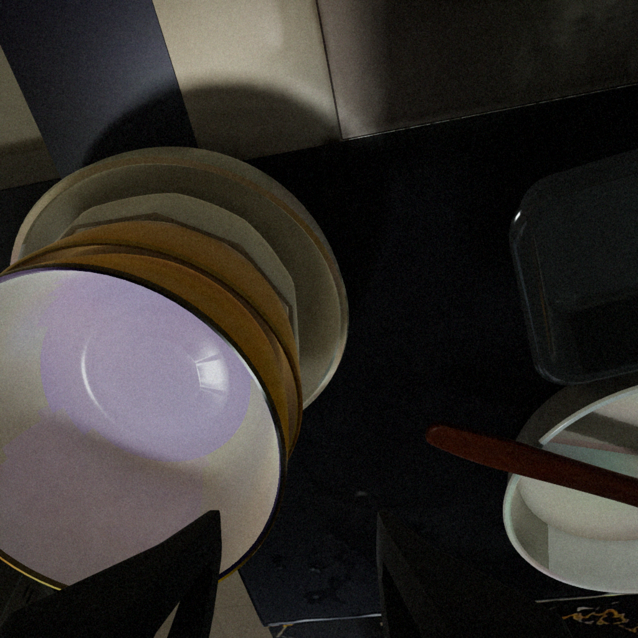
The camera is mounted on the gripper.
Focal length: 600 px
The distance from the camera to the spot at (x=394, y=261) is 33.3 centimeters.
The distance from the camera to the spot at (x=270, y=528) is 21.2 centimeters.
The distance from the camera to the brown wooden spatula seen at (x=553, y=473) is 34.8 centimeters.
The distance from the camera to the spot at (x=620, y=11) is 25.5 centimeters.
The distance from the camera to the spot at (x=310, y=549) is 47.5 centimeters.
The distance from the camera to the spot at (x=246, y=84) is 27.7 centimeters.
